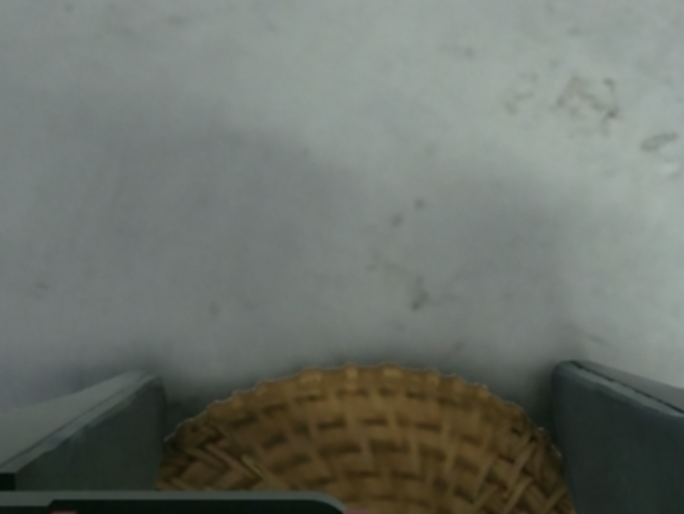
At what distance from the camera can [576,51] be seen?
0.533ft

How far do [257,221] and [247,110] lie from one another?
0.02m

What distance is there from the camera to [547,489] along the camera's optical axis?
176 millimetres

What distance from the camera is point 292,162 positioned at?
16.7 cm

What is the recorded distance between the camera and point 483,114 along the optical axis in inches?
6.50

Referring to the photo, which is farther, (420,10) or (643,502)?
(420,10)

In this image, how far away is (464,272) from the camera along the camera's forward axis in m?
0.17

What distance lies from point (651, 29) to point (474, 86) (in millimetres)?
31

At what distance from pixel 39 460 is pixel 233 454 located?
2.63 inches

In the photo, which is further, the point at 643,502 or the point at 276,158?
the point at 276,158

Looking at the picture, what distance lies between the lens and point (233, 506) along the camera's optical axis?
0.09 m

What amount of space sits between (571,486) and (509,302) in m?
0.03

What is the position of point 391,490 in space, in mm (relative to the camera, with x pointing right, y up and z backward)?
(9, -42, -176)

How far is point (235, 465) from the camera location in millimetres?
174

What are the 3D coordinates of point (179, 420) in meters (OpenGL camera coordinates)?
(-0.030, -0.030, -0.180)

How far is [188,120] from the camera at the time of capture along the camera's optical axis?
0.17 m

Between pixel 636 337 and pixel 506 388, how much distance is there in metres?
0.03

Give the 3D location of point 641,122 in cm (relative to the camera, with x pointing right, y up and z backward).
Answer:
(5.1, 2.3, -16.6)

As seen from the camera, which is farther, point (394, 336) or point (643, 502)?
point (394, 336)

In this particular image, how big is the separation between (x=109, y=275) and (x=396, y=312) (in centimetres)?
5.2

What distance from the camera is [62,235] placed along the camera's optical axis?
17.1 centimetres
